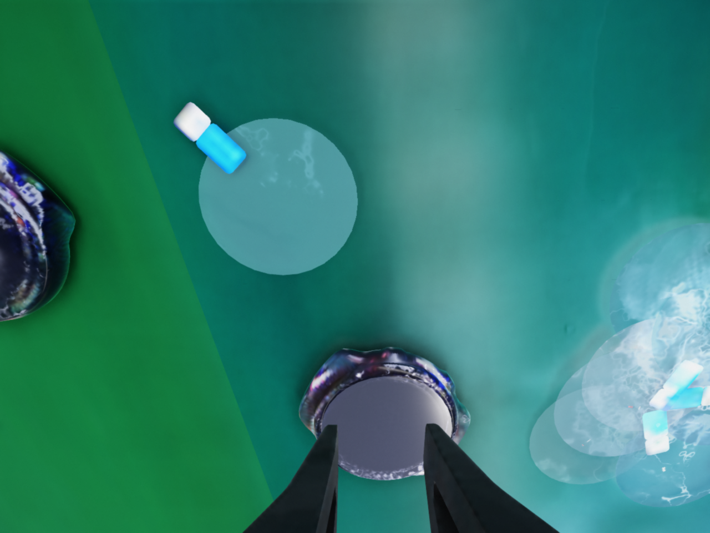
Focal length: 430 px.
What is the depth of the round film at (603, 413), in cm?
13.7
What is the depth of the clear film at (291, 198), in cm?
11.9
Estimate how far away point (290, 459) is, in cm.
15.7
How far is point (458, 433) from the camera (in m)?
0.141
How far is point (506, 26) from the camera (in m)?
0.106
